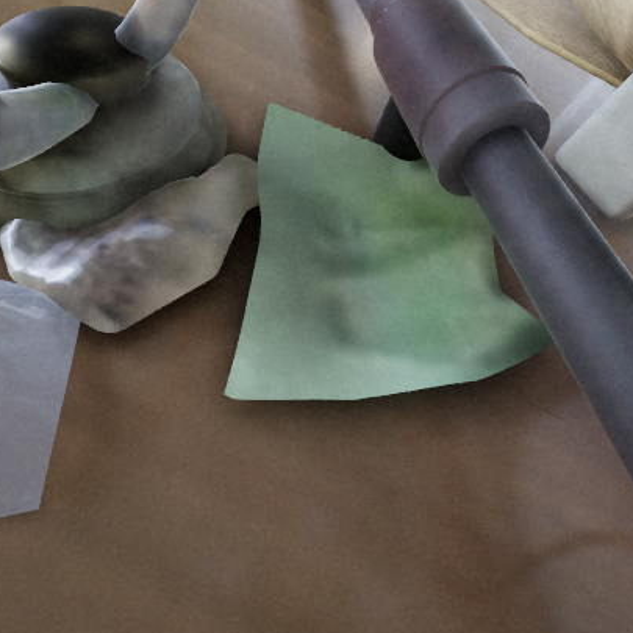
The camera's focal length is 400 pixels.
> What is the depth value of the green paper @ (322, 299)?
10.2 cm.
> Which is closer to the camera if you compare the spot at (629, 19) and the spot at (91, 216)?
The spot at (91, 216).
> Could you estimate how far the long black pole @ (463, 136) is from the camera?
9.2 cm.
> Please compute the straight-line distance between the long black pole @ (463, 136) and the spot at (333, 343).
5.9 cm.
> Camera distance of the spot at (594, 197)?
16.3 cm.
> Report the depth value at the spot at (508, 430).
10.5 cm.
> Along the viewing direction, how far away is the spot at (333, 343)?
9.6 cm.
